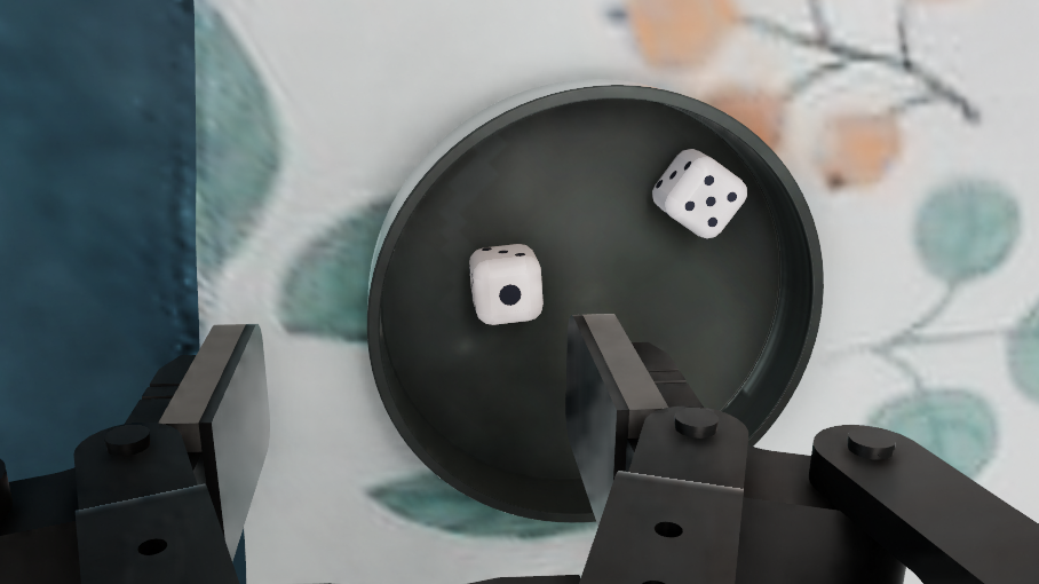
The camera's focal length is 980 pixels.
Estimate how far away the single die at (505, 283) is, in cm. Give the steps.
Actual size ≈ 1.4 cm
Opposite edges: (502, 246), (510, 322)
Size in the image = √((510 - 502)² + (322 - 246)²) = 76 px
Depth = focal length · actual size / size in the image = 980 · 1.4 / 76 = 18.1 cm
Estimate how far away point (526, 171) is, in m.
0.177
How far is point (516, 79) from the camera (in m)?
0.174
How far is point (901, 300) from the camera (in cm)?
19.8
